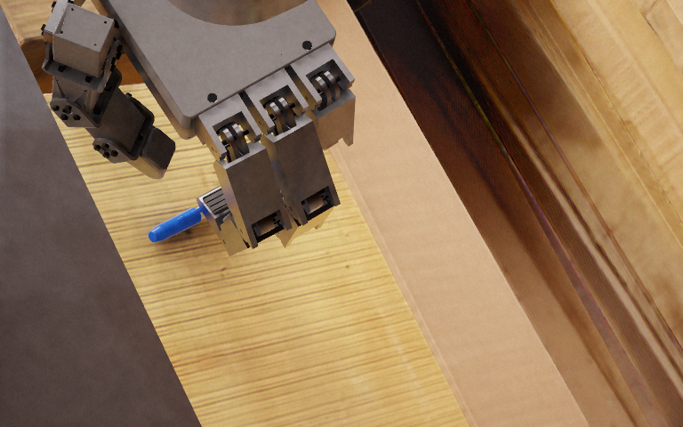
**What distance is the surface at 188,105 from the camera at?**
About 107.4 cm.

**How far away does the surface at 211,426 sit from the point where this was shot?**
About 114.0 cm.

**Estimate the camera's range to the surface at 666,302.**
About 206.8 cm.

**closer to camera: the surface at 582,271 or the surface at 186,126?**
The surface at 186,126.

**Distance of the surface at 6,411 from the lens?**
About 49.8 cm.

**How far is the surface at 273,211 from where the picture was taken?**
About 110.4 cm.

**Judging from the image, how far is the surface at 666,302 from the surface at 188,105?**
About 108.2 cm.

